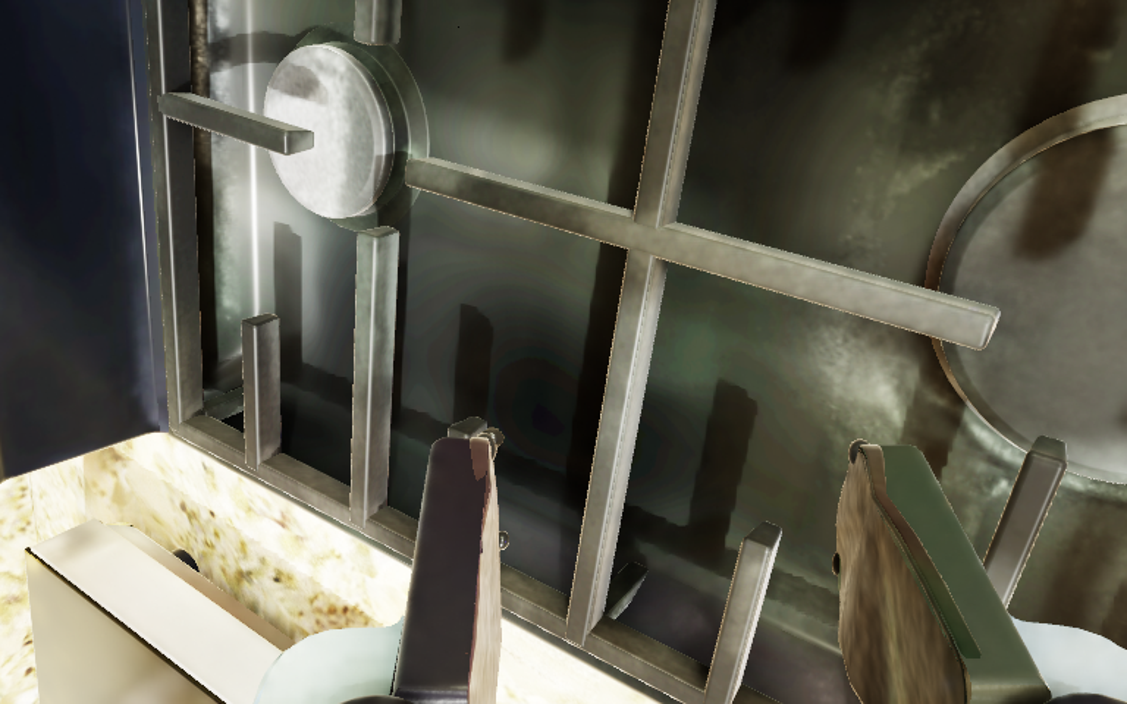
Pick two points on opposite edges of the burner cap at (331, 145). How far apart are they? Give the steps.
Actual size ≈ 6.1 cm
Edges: (319, 45), (340, 218)
Size in the image = √((340 − 319)² + (218 − 45)²) = 174 px
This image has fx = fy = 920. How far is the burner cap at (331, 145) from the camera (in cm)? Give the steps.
Distance from the camera = focal length × actual size / size in the image = 920 × 6.1 / 174 = 32.3 cm
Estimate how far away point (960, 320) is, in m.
0.198
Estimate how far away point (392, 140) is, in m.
0.323
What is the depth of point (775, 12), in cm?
25.1
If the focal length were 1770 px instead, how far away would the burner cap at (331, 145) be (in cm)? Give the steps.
Distance from the camera = focal length × actual size / size in the image = 1770 × 6.1 / 174 = 62.1 cm
